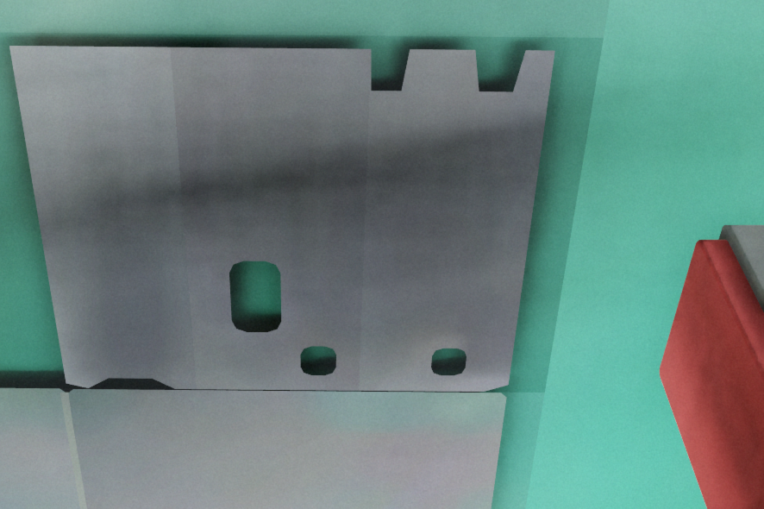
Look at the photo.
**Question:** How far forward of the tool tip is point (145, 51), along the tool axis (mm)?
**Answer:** around 20 millimetres

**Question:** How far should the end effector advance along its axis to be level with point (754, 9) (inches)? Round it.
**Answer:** around 1 inch

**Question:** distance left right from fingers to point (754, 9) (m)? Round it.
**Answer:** right 0.06 metres

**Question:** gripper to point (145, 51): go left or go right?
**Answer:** left

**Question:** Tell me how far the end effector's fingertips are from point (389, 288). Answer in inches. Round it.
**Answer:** around 1 inch

